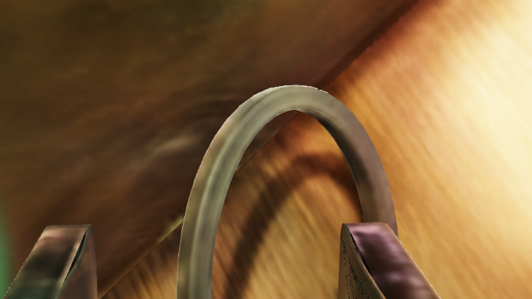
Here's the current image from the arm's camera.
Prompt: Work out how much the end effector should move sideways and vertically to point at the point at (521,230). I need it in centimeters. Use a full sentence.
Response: To point right at the point at (521,230), I need to shift 4.8 cm right and 0.5 cm up.

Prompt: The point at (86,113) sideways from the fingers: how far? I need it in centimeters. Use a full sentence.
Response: To be in line with the point at (86,113), the fingertips should slide 2.1 cm left.

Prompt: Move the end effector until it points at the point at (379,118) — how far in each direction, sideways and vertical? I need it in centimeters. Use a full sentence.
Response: You point straight at the point at (379,118) after moving 3.0 cm right and 1.8 cm up.

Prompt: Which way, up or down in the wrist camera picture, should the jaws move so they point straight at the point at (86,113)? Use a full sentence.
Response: For pointing at the point at (86,113), the required shift in the wrist image is up.

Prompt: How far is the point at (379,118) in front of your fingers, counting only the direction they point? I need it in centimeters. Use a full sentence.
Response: The fingertips would draw level with the point at (379,118) after a forward move of 2.8 cm.

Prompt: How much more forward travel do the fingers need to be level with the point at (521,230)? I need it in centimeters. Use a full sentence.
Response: Along the tool axis, the point at (521,230) sits beyond the tool tip by 0.7 cm.

